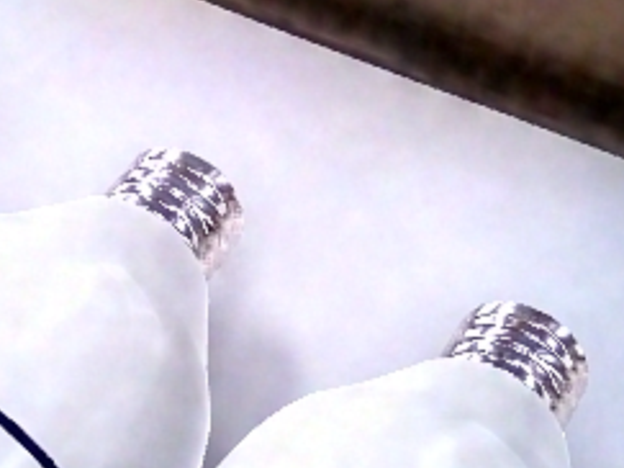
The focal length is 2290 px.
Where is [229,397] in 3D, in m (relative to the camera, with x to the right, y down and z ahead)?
(-0.015, 0.030, 0.421)

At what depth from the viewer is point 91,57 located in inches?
18.64

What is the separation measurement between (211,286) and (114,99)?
0.052 meters

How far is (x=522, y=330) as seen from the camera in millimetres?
385

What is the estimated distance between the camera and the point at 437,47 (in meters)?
0.465

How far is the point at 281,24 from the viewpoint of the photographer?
479mm

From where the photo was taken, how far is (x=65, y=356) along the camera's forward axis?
13.49 inches

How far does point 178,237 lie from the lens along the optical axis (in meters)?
0.389

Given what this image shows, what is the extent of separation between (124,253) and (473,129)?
11.8 cm

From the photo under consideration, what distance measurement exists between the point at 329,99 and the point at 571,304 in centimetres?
6.9

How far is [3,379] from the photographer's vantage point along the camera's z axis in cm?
33.5

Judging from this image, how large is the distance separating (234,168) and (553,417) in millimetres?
111

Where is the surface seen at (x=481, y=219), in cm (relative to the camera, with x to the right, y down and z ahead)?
(3.3, -0.3, 45.1)

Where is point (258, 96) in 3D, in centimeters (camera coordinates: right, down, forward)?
(-1.1, -2.8, 46.9)

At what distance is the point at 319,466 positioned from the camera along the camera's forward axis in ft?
1.074

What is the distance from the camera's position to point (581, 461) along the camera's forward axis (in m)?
0.415
